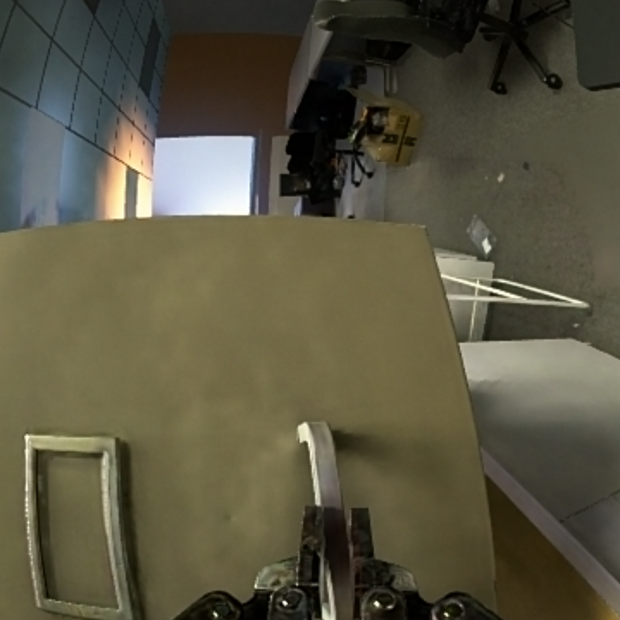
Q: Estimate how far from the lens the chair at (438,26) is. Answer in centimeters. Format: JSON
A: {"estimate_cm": 96}
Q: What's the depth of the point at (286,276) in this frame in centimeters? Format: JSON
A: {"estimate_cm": 20}
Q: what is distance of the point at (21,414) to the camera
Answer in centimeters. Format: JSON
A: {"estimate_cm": 14}
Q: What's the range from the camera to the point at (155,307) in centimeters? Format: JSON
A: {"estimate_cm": 18}
